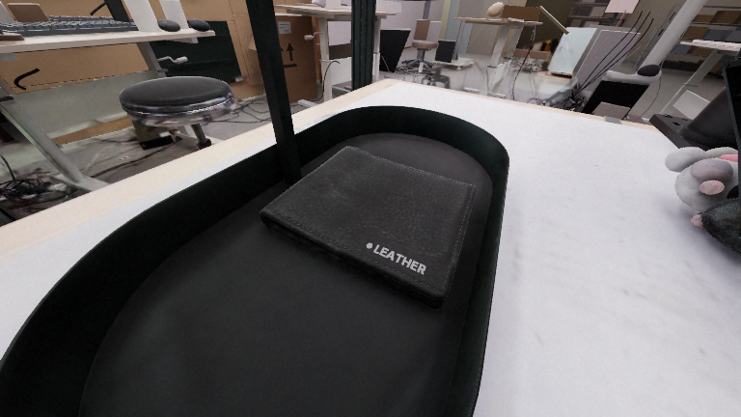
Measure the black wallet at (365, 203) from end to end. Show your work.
Real size ~ 10.8 cm
Edges: (306, 175), (460, 250)
Size in the image = sqrt((460 - 306)**2 + (250 - 175)**2) = 171 px
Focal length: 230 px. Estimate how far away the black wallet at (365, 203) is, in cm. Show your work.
Distance = focal length * real size / size in the image = 230 * 10.8 / 171 = 14.5 cm
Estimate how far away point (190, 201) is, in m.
0.124
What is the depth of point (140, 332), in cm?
9.5
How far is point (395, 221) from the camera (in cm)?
13.4
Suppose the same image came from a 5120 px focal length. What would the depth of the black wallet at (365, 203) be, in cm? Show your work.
Distance = focal length * real size / size in the image = 5120 * 10.8 / 171 = 323.4 cm
